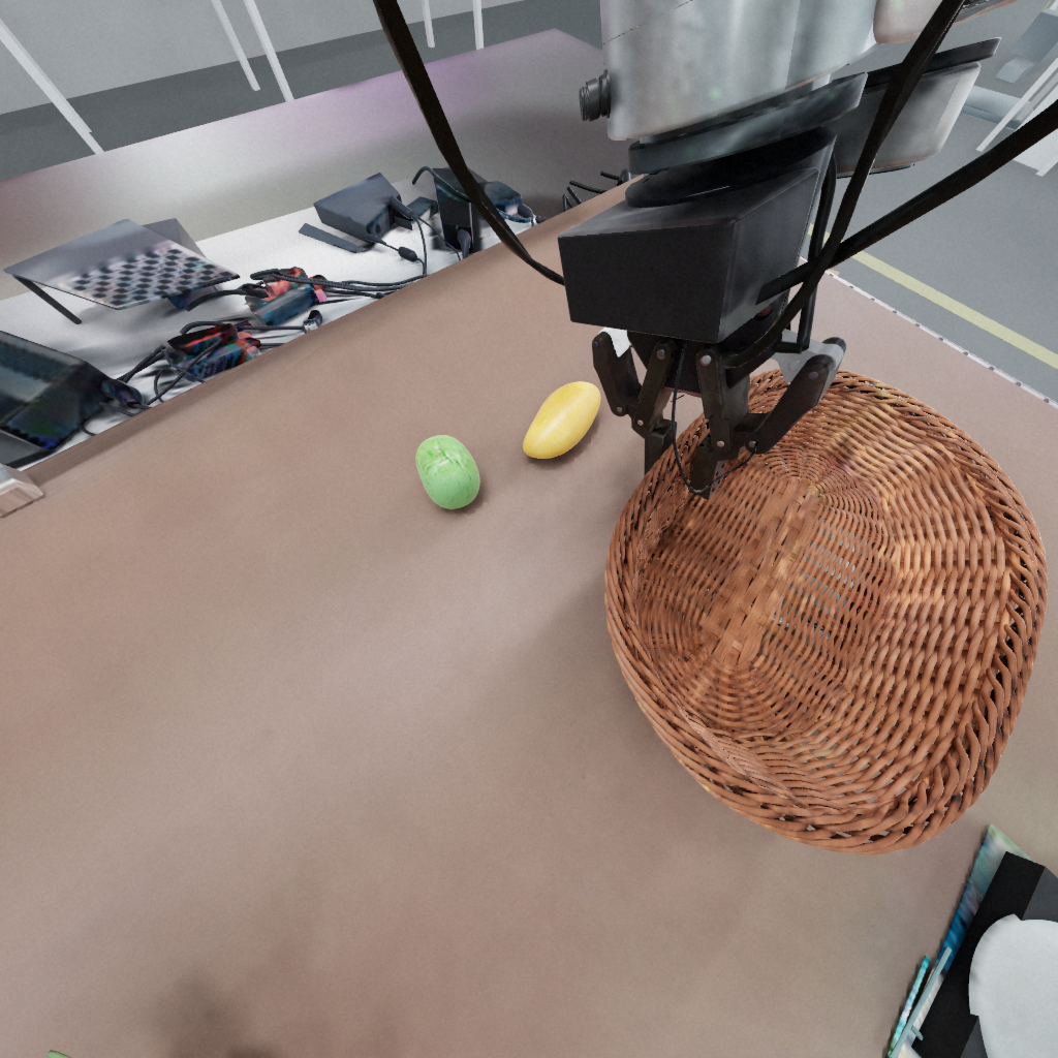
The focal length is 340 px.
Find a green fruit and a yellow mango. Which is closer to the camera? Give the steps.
Green fruit: pixel (448, 485), depth ~ 34.3 cm
Yellow mango: pixel (564, 415), depth ~ 38.6 cm
Compare the depths: 34.3 < 38.6
Answer: green fruit
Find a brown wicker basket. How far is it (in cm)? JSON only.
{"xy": [876, 450], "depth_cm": 29.7}
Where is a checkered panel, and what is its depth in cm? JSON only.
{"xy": [111, 258], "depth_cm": 46.1}
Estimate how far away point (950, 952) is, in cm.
26.0
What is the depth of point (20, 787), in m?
0.29
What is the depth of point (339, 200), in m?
0.60
